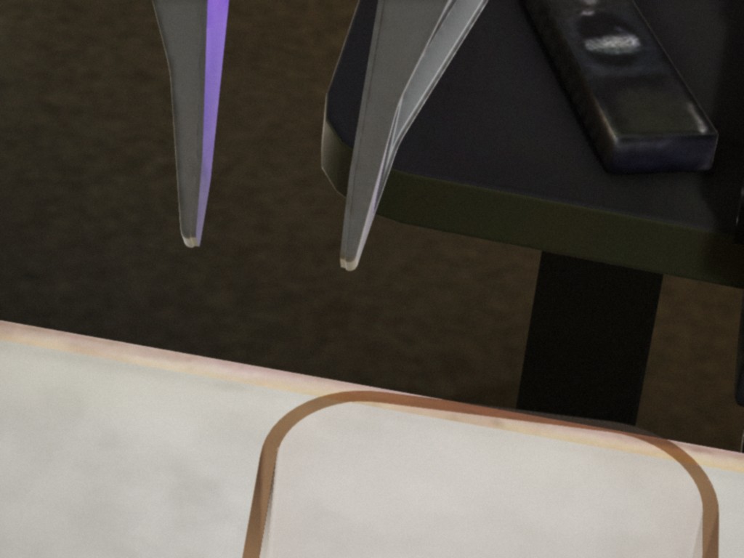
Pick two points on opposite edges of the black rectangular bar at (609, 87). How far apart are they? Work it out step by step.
Real size ≈ 3.8 cm
Endpoints: (575, 105), (670, 58)
Apparent size = sqrt((670 - 575)^2 + (105 - 58)^2) = 106 px
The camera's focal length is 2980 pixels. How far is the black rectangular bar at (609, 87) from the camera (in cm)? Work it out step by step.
Distance from the camera = focal length * real size / apparent size = 2980 * 3.8 / 106 = 106.8 cm
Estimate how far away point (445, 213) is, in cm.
103.6
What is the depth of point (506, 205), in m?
1.028
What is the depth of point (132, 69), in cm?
221.9
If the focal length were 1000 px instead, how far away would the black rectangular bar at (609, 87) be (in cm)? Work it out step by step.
Distance from the camera = focal length * real size / apparent size = 1000 * 3.8 / 106 = 35.8 cm
